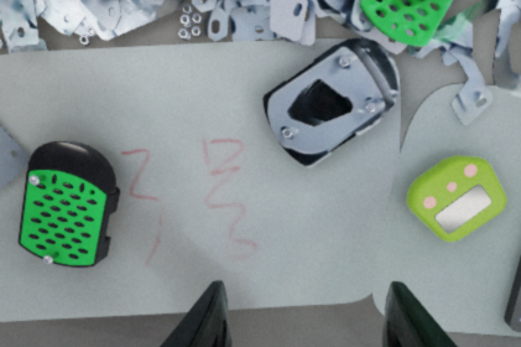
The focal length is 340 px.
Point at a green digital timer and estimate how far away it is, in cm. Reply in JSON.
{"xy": [454, 191], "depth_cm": 27.6}
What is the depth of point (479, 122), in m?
0.282
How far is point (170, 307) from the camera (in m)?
0.326
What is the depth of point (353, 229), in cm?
30.7
